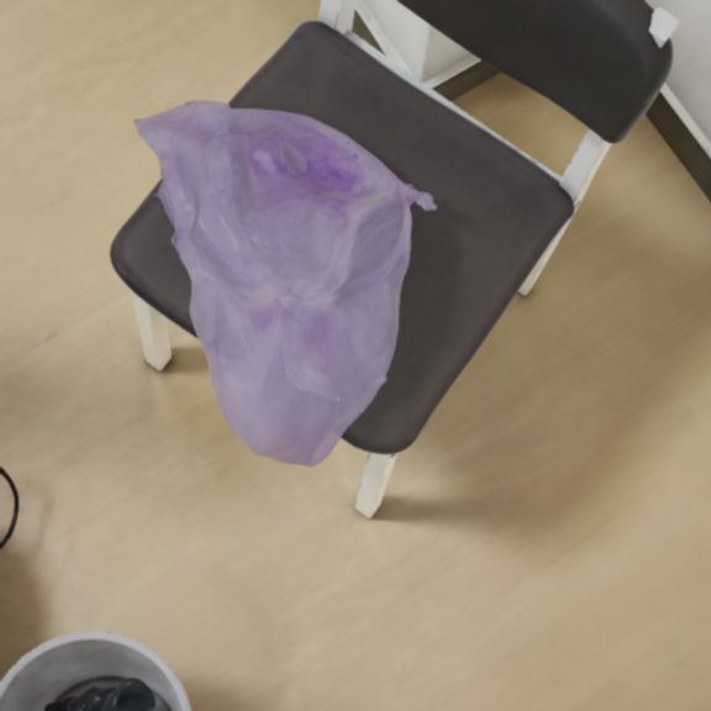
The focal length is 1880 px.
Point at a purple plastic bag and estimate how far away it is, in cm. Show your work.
Pixel: (309, 269)
Endpoints: (190, 302), (410, 236)
Apparent size = √((410 - 190)² + (302 - 236)²) = 230 px
Real size ≈ 24.1 cm
Depth = focal length × real size / apparent size = 1880 × 24.1 / 230 = 197.0 cm
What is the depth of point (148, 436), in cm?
242.9
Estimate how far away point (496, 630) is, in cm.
240.5
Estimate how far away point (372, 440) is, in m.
2.007
